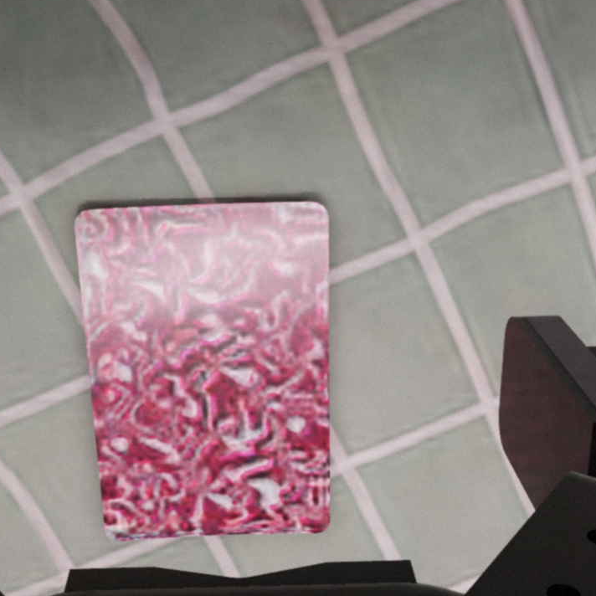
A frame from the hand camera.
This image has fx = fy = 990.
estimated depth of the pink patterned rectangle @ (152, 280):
22.4 cm
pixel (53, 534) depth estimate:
24.9 cm
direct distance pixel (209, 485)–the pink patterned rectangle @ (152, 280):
5.6 cm
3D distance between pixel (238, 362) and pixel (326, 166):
5.0 cm
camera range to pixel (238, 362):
23.3 cm
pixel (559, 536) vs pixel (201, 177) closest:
Pixel (559, 536)
